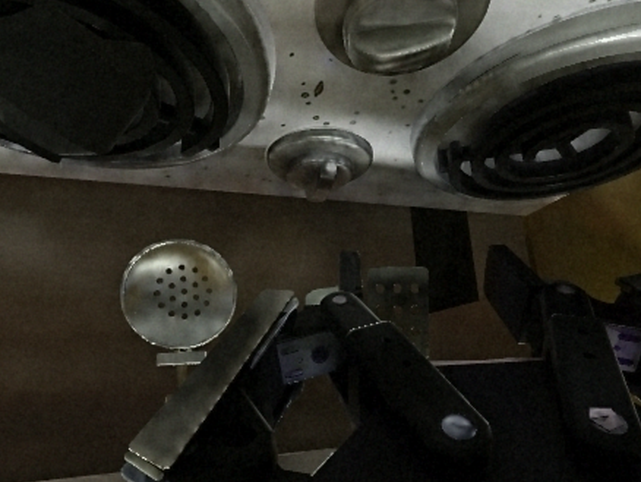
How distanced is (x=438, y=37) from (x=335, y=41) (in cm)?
3.4

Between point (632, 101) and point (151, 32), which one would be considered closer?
point (151, 32)

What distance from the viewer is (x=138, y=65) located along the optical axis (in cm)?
6.1

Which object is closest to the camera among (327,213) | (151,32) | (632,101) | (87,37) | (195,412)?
(87,37)

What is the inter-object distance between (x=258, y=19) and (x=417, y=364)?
0.109m

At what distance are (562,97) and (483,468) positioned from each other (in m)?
0.139

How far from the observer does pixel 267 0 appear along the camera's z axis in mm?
131

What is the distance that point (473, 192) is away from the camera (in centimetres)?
22.7

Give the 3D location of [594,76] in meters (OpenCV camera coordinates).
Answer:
(0.099, -0.058, 0.149)

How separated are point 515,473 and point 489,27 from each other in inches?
5.35

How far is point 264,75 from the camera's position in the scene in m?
0.146

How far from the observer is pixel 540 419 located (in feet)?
0.251

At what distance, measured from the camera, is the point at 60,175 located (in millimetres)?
229

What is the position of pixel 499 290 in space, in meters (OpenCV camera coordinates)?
(0.066, 0.018, 0.149)

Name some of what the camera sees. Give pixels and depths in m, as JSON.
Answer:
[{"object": "hanging strainer", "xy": [130, 293], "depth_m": 0.169}, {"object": "stove knob", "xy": [417, 10], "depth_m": 0.122}, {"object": "spatula", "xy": [409, 274], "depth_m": 0.191}]

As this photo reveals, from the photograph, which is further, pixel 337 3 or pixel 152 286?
pixel 152 286

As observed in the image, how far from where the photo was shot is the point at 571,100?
0.152m

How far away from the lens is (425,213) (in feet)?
0.948
